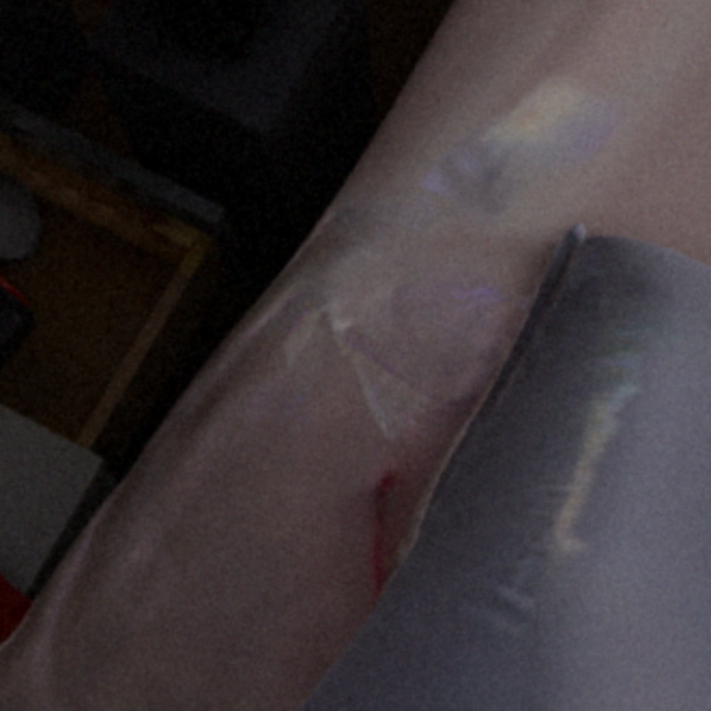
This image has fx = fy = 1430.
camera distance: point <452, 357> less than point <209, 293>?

yes

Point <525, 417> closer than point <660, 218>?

yes

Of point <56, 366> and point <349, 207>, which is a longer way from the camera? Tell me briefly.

It's point <56, 366>.

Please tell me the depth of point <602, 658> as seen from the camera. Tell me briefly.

Maybe 358 millimeters.

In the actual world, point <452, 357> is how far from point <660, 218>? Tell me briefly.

My estimate is 144 millimeters.

